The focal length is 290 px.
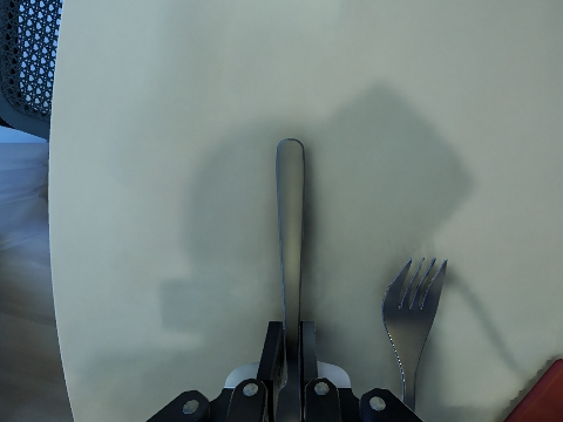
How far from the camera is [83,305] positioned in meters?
0.163

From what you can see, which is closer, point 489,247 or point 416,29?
point 416,29

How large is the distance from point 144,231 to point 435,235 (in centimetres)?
14.4

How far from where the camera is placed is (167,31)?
12.5cm

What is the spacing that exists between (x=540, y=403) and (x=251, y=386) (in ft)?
0.511

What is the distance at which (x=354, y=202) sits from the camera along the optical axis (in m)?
0.137

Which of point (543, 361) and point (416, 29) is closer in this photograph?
point (416, 29)

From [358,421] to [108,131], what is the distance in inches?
6.12

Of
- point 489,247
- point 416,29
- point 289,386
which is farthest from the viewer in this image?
point 289,386

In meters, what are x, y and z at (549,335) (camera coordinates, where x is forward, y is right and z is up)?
(0.145, 0.142, -0.066)

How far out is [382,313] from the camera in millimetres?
148

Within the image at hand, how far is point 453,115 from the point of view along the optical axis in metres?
0.123

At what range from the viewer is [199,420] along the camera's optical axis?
99mm

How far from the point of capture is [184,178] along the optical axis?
141mm

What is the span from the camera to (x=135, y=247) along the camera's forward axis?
153 millimetres

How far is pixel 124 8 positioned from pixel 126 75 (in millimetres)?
27

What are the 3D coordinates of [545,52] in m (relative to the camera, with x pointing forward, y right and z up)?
(0.112, 0.115, 0.069)
